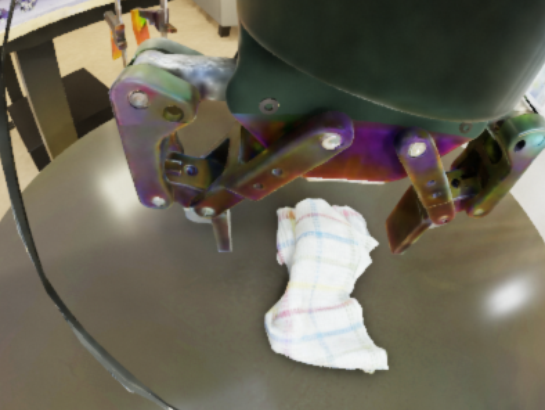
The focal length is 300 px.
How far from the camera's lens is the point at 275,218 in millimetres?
385

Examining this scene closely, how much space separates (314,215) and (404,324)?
17.6 centimetres

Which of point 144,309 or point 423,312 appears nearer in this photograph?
point 144,309

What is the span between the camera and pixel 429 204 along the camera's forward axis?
0.102 meters

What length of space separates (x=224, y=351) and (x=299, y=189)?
236 millimetres

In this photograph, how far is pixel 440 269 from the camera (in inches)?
15.33

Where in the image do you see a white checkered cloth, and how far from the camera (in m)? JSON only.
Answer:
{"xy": [316, 244], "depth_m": 0.328}

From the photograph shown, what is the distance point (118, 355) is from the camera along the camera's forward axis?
25.0 cm

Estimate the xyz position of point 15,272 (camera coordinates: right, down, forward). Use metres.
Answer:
(-0.306, 0.077, 0.266)

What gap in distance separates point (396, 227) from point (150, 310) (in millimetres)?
252

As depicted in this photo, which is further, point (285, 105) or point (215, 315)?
point (215, 315)

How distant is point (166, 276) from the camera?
0.311 m

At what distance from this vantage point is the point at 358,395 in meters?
0.272

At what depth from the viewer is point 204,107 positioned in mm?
492

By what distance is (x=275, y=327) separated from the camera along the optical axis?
0.284 m

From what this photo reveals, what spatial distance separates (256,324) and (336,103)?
0.894 ft

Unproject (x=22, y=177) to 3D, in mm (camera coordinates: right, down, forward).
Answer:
(-1234, -157, 1154)
